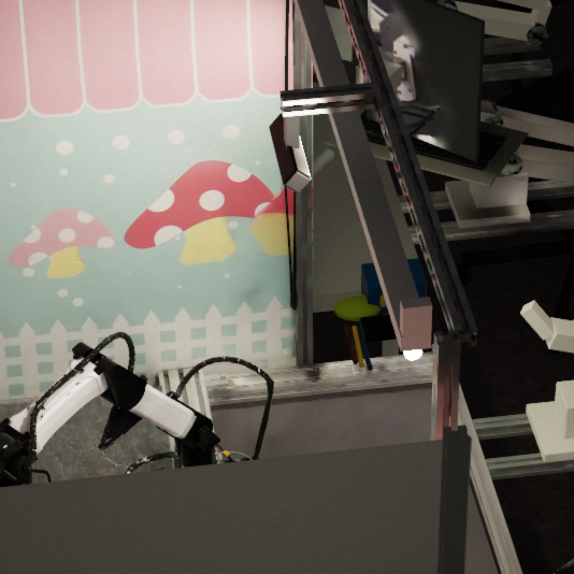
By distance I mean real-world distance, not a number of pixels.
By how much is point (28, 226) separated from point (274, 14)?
620mm

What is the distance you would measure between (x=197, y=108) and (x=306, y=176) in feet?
2.45

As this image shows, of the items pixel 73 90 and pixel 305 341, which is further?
pixel 305 341

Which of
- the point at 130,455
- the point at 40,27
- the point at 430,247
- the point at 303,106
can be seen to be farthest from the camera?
the point at 130,455

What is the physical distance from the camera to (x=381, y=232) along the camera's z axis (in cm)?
332.5

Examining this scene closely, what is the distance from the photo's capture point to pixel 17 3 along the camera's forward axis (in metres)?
3.99

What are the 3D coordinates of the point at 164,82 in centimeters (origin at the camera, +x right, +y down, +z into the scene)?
(-21.9, -36.7, 413.1)

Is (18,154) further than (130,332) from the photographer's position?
No

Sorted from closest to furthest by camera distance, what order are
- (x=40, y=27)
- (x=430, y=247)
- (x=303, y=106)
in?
(x=430, y=247)
(x=303, y=106)
(x=40, y=27)

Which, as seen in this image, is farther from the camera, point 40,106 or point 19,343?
point 19,343

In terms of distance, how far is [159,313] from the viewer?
4.45 metres

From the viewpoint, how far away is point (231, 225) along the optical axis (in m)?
4.35

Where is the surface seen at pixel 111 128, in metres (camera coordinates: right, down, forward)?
(-0.318, -0.287, 4.172)

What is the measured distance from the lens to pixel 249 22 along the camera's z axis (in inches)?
160.63

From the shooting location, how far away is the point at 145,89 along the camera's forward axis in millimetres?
4135

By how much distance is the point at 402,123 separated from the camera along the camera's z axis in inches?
134.27

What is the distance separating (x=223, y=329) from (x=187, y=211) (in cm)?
29.9

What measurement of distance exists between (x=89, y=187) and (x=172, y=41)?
33.9 cm

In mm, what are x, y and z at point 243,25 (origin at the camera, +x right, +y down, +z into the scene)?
(-77, -463, 4082)

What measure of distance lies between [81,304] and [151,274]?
0.484ft

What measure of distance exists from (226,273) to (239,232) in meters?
0.10

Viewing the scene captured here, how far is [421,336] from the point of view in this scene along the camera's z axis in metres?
3.13

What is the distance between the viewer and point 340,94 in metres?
3.48
